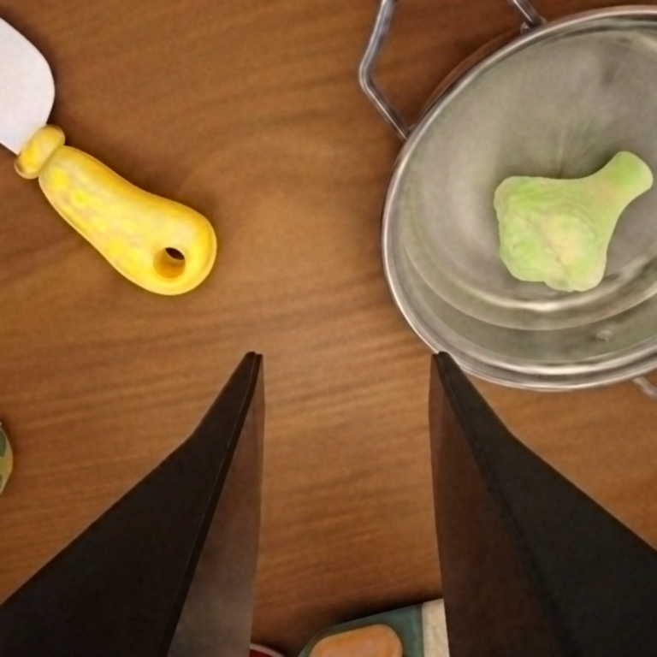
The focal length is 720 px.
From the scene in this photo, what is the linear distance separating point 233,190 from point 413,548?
16.8 cm

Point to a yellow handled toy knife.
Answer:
(145, 228)

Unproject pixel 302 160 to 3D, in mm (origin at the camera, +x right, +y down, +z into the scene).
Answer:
(-7, -46, 196)

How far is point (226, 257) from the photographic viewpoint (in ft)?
0.70

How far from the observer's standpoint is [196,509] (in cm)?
8.2

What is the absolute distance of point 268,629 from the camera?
0.33 meters

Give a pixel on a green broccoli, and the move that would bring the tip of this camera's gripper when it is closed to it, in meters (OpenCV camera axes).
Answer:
(533, 217), offset (0.046, -0.036, 0.048)

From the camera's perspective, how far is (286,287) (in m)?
0.22

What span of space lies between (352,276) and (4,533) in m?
0.18

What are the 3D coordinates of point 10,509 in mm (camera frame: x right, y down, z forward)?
(-124, 70, 281)

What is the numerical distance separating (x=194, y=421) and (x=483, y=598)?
17.5 cm

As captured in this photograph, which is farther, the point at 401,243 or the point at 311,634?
the point at 311,634

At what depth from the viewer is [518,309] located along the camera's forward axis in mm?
220

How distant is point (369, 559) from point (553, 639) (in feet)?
0.79

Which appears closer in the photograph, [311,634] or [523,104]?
[523,104]

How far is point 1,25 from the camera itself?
0.566 feet

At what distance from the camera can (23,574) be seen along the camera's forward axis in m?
0.30

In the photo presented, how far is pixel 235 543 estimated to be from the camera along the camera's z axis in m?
0.10

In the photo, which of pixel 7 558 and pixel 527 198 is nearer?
pixel 527 198
